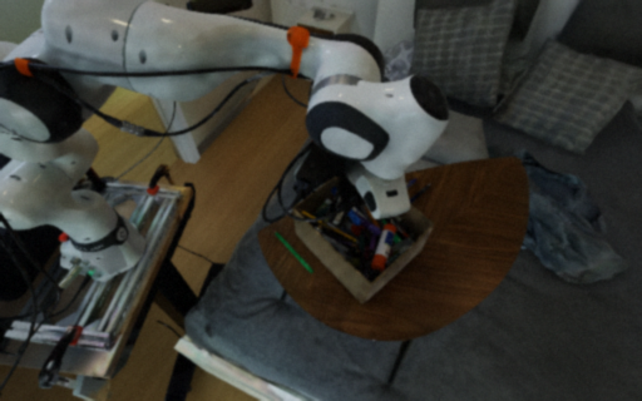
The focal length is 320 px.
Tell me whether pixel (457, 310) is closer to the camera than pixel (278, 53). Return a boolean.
False
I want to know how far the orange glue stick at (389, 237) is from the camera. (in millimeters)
676
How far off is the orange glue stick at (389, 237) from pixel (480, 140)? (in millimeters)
935
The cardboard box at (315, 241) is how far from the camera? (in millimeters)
684
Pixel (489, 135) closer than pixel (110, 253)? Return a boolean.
False
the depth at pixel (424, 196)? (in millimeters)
851
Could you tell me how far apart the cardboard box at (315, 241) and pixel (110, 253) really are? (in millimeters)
562
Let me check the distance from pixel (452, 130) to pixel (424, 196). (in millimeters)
649
